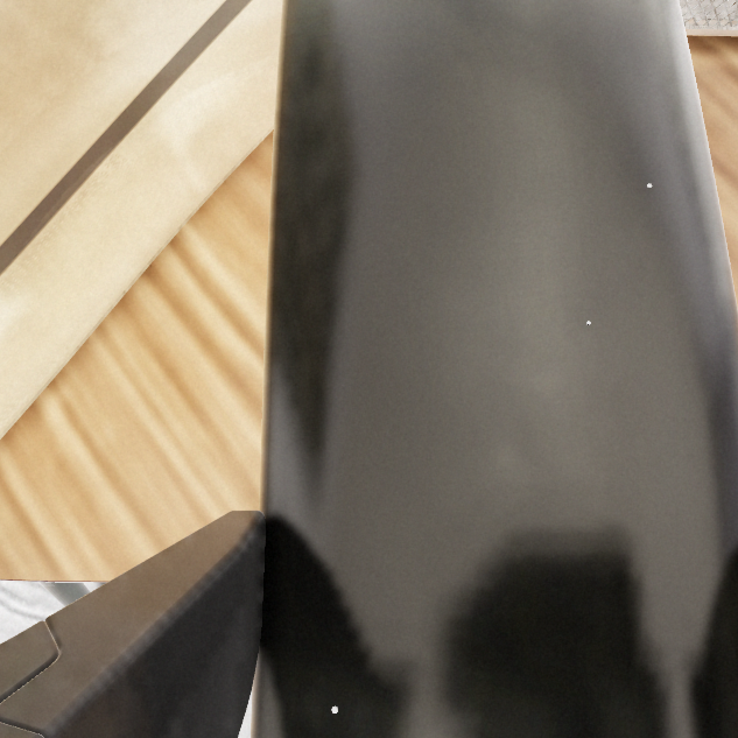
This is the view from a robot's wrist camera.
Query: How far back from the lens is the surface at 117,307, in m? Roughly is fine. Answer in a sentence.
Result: The z-distance from the camera to the surface at 117,307 is 0.23 meters.
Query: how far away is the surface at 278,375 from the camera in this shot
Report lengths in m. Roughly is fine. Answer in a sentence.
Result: In this image, the depth of the surface at 278,375 is roughly 0.11 meters.
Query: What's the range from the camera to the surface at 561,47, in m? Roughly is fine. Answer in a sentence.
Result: The surface at 561,47 lies at roughly 0.12 meters from the camera.
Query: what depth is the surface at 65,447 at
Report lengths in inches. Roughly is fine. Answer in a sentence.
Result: The surface at 65,447 is at a depth of 9 inches.
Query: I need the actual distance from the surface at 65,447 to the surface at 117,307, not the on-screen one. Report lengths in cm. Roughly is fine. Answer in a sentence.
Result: The real-world distance between the surface at 65,447 and the surface at 117,307 is approximately 4 centimeters.
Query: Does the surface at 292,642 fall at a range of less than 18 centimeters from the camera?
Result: Yep.
